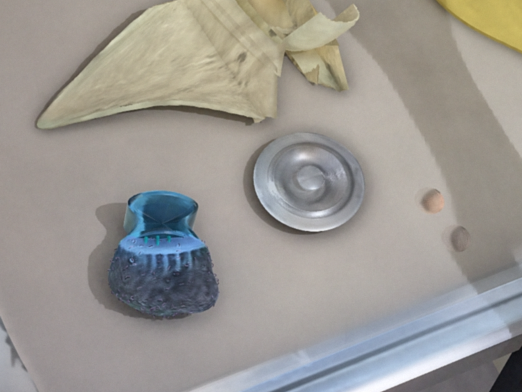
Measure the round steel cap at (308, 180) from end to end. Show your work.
Real size: about 8.6 cm
Edges: (259, 156), (359, 206)
Size in pixels = sqrt((359 - 259)^2 + (206 - 156)^2) = 112 px
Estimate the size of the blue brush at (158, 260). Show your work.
Real size: about 9.2 cm
Edges: (145, 192), (170, 315)
Size in pixels = sqrt((170 - 145)^2 + (315 - 192)^2) = 126 px
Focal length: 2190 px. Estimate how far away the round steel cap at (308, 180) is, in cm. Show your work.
Depth = focal length * real size / size in pixels = 2190 * 8.6 / 112 = 168.2 cm
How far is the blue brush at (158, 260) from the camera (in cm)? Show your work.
Depth = focal length * real size / size in pixels = 2190 * 9.2 / 126 = 159.9 cm
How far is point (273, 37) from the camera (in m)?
1.715
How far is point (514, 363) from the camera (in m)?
1.720
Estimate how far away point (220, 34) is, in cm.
172.4
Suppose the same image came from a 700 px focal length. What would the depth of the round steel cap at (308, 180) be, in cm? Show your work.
Depth = focal length * real size / size in pixels = 700 * 8.6 / 112 = 53.8 cm
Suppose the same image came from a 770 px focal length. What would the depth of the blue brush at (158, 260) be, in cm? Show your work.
Depth = focal length * real size / size in pixels = 770 * 9.2 / 126 = 56.2 cm
